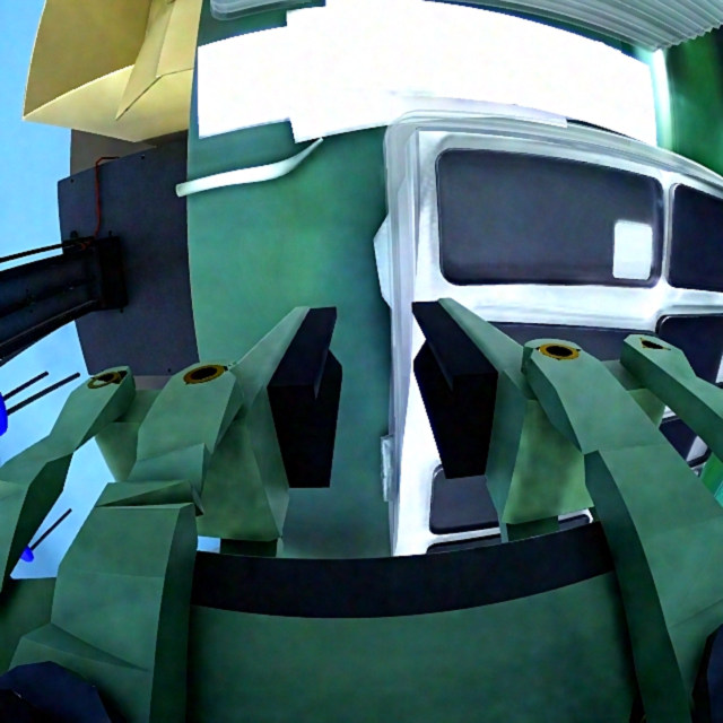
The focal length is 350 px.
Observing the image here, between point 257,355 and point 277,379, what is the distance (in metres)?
0.01

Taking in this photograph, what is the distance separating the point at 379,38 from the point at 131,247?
2.326 feet

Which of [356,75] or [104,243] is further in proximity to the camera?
[104,243]

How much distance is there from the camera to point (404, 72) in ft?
0.59

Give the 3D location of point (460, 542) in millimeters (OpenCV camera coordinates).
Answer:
(89, 164, 282)

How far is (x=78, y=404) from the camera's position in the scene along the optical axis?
1.54 inches

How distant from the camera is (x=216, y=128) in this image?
0.656 feet

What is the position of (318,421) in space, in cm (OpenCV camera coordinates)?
(-0.9, 1.2, 7.0)

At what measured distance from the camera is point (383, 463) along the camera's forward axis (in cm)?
30.2

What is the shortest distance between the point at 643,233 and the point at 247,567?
0.28 meters

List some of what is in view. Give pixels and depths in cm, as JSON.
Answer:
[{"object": "phone cases", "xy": [565, 240], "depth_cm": 18.7}, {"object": "blank strip", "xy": [258, 92], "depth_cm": 19.0}, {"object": "white paper sheets", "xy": [447, 59], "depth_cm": 17.6}]

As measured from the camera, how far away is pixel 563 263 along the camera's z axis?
7.58 inches

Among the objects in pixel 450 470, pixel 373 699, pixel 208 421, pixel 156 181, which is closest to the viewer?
pixel 373 699

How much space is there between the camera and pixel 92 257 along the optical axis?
594mm

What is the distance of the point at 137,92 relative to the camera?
269 mm

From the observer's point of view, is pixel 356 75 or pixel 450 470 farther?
pixel 356 75

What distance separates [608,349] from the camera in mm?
211
